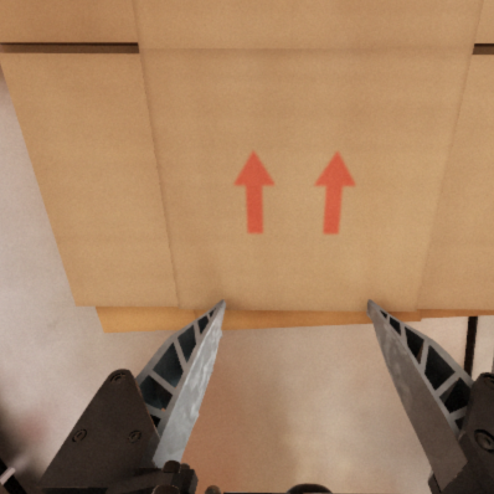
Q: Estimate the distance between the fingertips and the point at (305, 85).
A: Approximately 11.5 cm
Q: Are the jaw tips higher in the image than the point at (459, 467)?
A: Yes
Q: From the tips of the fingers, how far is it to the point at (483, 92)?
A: Approximately 13.8 cm
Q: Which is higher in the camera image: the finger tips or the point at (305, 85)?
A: The point at (305, 85)
